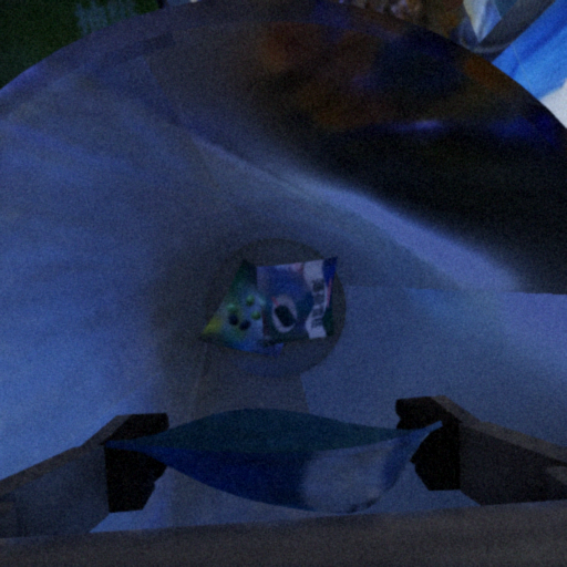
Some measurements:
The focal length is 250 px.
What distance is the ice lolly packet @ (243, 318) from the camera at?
Approximately 281 mm
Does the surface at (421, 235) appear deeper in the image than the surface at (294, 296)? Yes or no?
No
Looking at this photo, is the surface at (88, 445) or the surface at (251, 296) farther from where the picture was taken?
The surface at (251, 296)
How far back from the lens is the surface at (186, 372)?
Approximately 231 mm
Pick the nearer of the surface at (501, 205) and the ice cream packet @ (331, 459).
The ice cream packet @ (331, 459)
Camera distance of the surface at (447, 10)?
Approximately 677 mm
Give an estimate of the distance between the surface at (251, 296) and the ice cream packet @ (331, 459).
Approximately 234 mm
